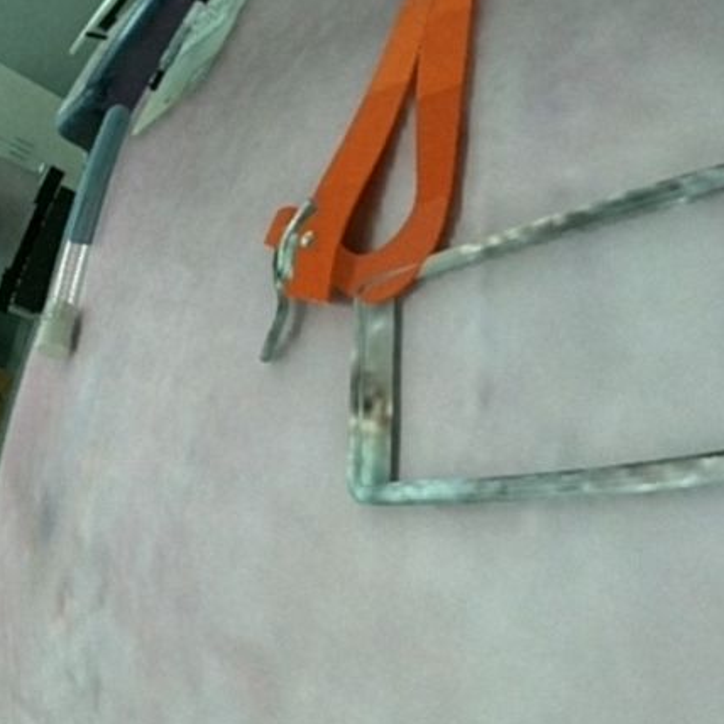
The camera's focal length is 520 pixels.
Between the blue-grey tube @ column 68, row 268 and the clear badge holder @ column 567, row 320, the one closer to the camera is the clear badge holder.
Between the orange lanyard @ column 300, row 249 and point column 16, row 567, the one closer to the camera is the orange lanyard @ column 300, row 249.
Between point column 344, row 413 and point column 291, row 107, the one closer to the camera is point column 344, row 413.
Between point column 5, row 308 and point column 364, row 684, the one closer to the camera is point column 364, row 684.
Between point column 213, row 702 and point column 701, row 559, the one closer to the camera is point column 701, row 559.
